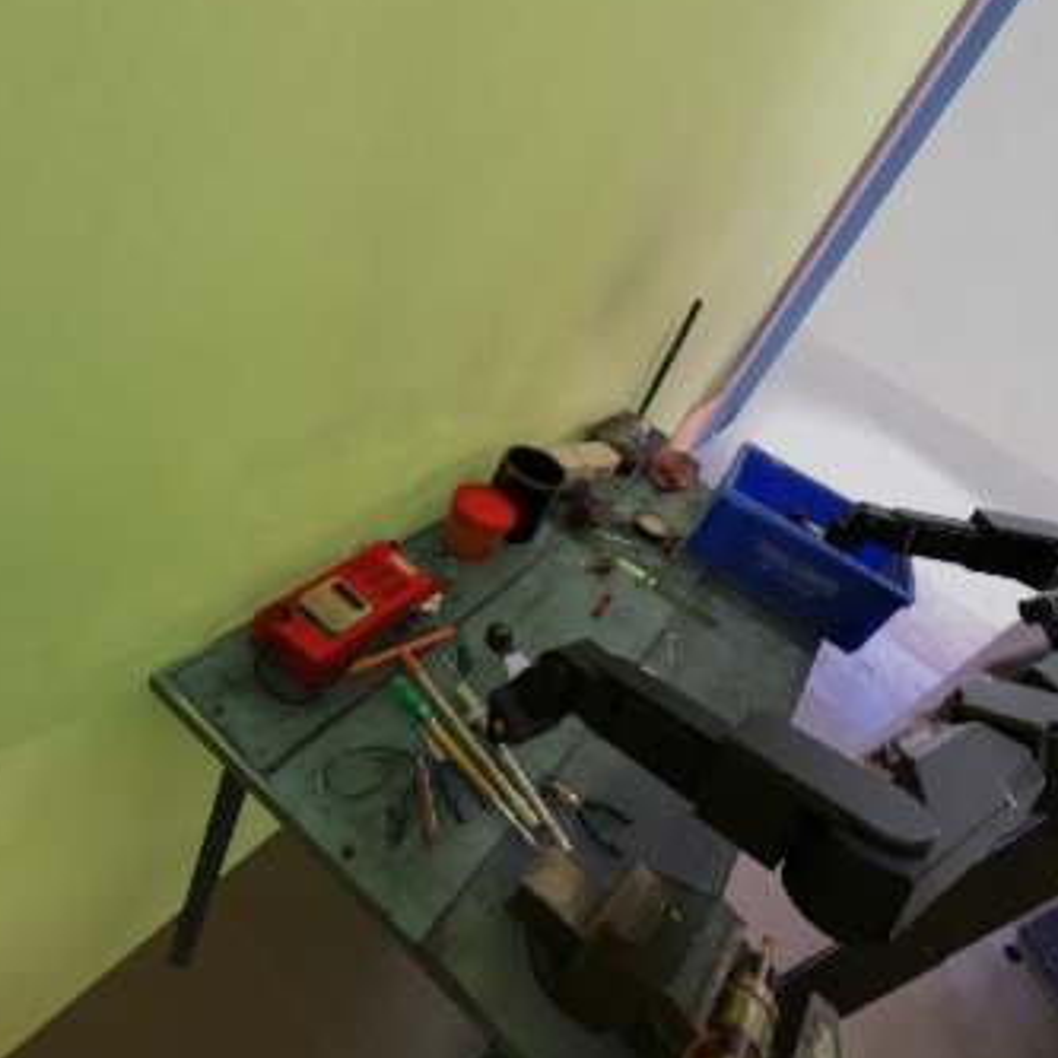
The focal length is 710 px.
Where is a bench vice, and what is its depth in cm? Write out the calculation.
Position in the image: (624, 945)
Edge pixels: (633, 1054), (746, 922)
Apparent span = √((746 - 633)² + (1054 - 922)²) = 174 px
Physical span ≈ 16.7 cm
Depth = focal length × physical span / apparent span = 710 × 16.7 / 174 = 68.1 cm
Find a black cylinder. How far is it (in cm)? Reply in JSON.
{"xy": [516, 478], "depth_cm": 124.0}
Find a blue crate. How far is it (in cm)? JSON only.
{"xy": [754, 490], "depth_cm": 165.9}
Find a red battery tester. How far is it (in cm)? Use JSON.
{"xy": [382, 579], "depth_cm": 103.0}
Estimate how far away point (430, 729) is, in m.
0.919
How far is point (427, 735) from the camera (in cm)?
91.0
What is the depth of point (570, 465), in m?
1.513
